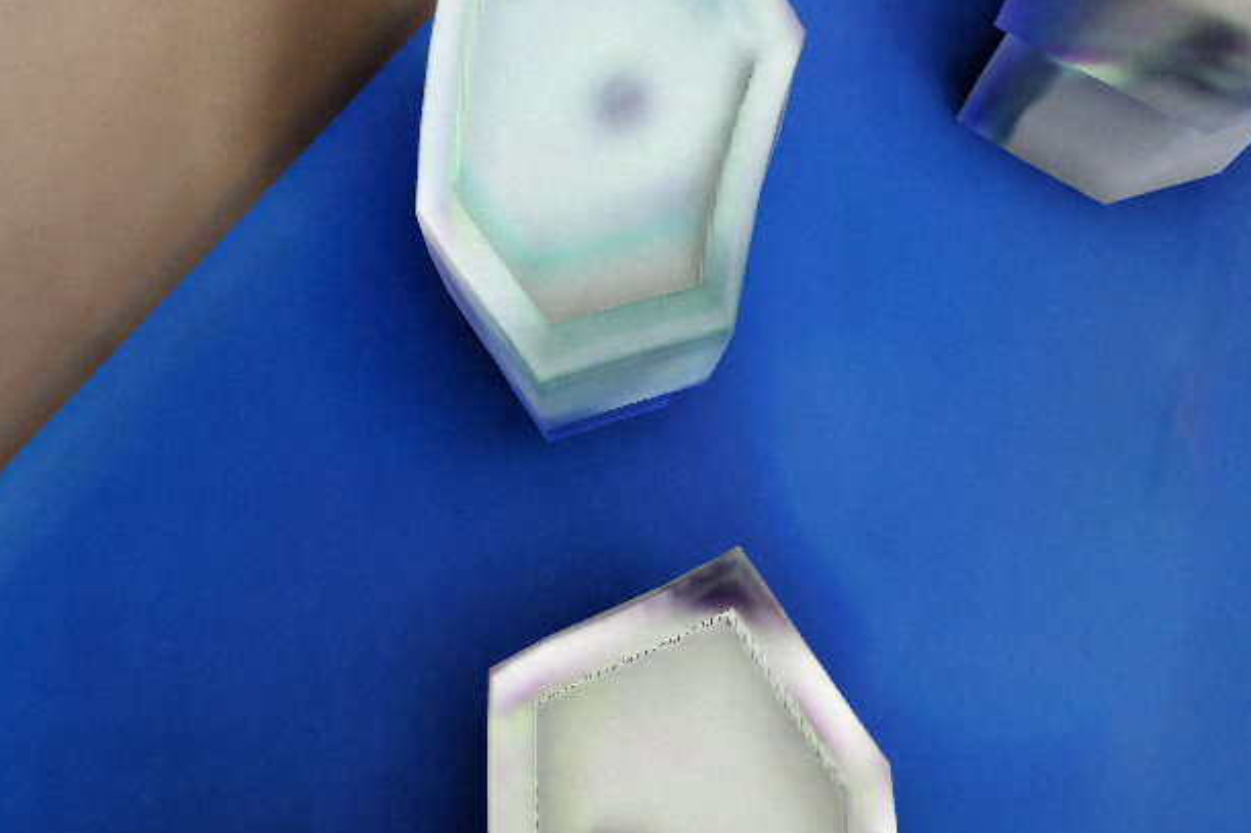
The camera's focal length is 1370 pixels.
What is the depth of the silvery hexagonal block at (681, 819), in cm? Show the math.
Real span ≈ 3.4 cm
Edges: (487, 819), (894, 819)
Span in the image = 894 - 487 = 407 px
Depth = focal length · real span / span in the image = 1370 · 3.4 / 407 = 11.4 cm
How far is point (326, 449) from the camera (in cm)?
17.8
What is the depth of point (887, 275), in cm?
18.0
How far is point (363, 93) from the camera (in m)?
0.185
